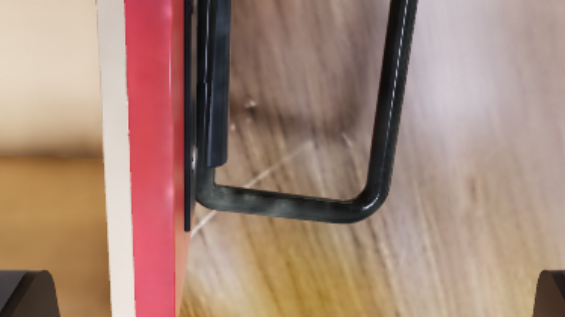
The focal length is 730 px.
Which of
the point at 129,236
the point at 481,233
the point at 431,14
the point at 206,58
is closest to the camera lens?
the point at 129,236

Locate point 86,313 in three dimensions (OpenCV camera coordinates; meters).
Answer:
(-0.047, 0.037, 0.182)

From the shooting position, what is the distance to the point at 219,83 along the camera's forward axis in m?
0.196

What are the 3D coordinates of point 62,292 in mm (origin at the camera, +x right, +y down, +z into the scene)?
(-55, 34, 189)

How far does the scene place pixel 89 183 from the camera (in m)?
0.239

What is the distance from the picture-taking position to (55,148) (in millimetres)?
252

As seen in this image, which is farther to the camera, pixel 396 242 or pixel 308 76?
pixel 396 242

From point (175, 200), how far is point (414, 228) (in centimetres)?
13.0

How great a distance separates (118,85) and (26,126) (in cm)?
11.0

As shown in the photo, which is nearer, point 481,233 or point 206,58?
point 206,58

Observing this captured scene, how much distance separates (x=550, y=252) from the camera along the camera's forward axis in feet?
0.909

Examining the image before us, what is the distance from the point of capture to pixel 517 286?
284mm

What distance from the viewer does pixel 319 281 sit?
0.287m

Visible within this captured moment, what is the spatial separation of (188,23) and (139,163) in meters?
0.035

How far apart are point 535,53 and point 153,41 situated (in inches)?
5.80

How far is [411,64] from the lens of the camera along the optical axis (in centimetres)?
24.5

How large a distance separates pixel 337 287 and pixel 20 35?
0.148m

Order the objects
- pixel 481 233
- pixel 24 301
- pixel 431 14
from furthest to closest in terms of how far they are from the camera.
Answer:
1. pixel 481 233
2. pixel 431 14
3. pixel 24 301

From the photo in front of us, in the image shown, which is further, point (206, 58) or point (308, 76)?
point (308, 76)

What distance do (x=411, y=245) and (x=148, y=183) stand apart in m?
0.143

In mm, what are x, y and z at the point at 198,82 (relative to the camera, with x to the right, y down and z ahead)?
(-22, -20, 195)

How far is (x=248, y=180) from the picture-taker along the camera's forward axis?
268mm

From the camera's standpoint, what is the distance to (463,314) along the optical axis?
291 millimetres
